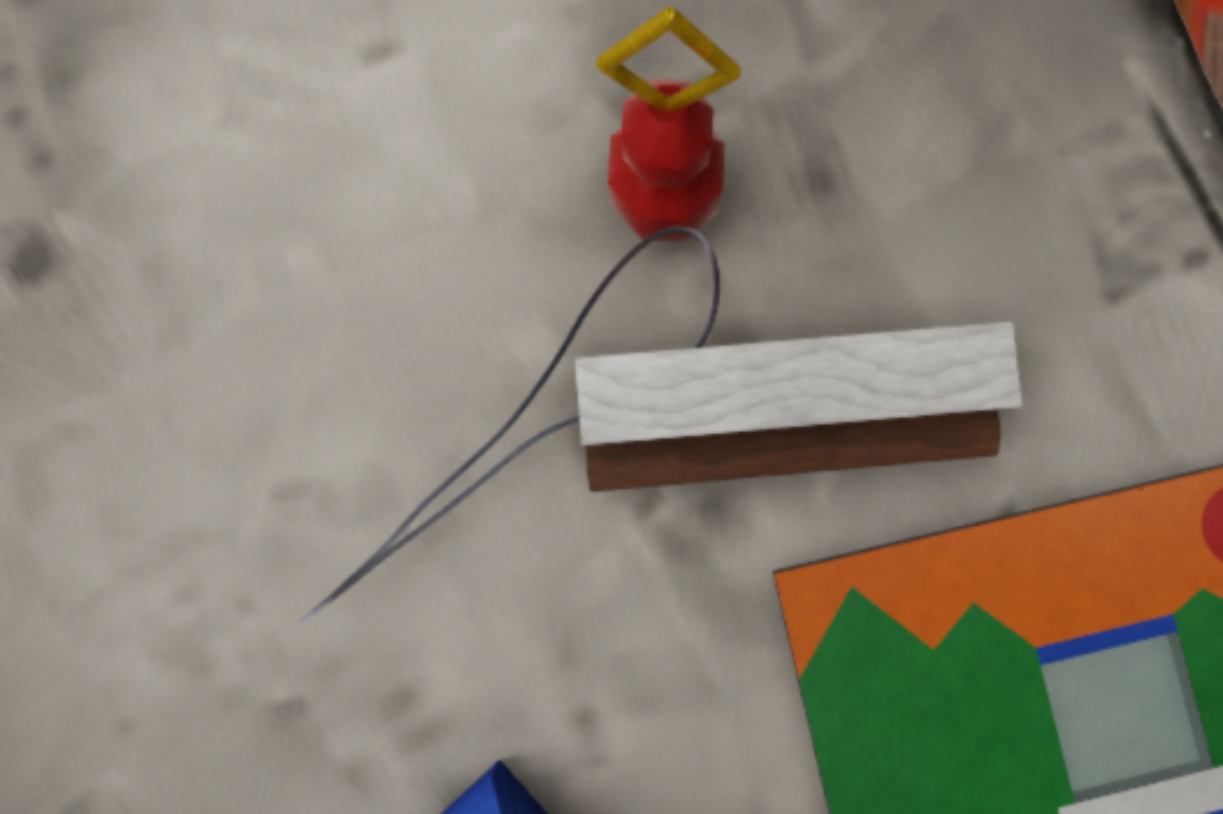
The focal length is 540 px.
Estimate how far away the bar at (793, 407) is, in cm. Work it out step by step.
Actual size ≈ 10.7 cm
Opposite edges: (580, 425), (1020, 388)
Size in the image = sqrt((1020 - 580)^2 + (425 - 388)^2) = 442 px
Distance from the camera = focal length * actual size / size in the image = 540 * 10.7 / 442 = 13.1 cm
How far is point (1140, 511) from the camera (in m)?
0.151
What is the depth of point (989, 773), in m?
0.147
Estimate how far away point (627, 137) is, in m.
0.117
